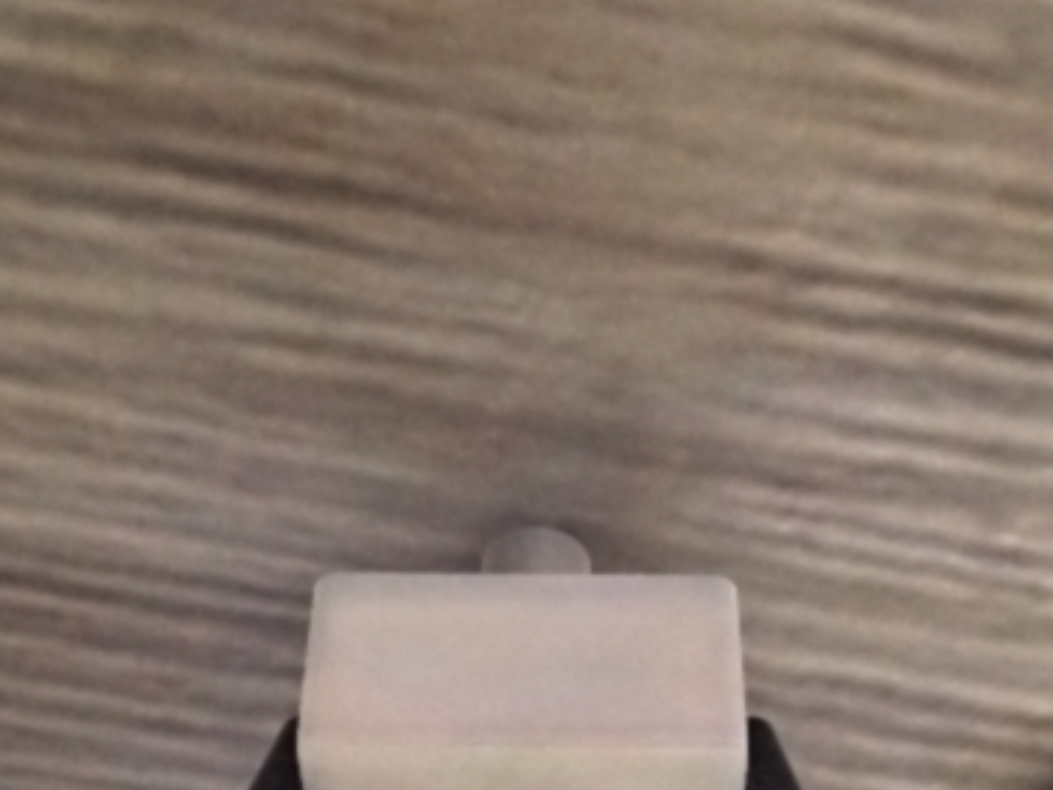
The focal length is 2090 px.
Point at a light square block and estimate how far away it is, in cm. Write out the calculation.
Pixel: (466, 718)
Endpoints: (303, 775), (744, 775)
Size in the image = 744 − 303 = 441 px
True size ≈ 2.9 cm
Depth = focal length × true size / size in the image = 2090 × 2.9 / 441 = 13.7 cm
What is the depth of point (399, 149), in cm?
13.8
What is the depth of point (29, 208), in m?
0.141
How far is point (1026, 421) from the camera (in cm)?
15.6
